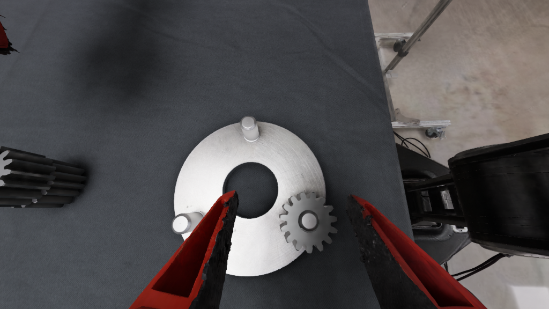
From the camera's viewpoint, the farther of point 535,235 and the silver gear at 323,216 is point 535,235.
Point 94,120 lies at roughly nineteen centimetres from the camera.
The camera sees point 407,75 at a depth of one hundred twenty-nine centimetres.
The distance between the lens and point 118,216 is sixteen centimetres.
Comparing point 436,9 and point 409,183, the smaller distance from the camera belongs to point 409,183.
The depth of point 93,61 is twenty-one centimetres.
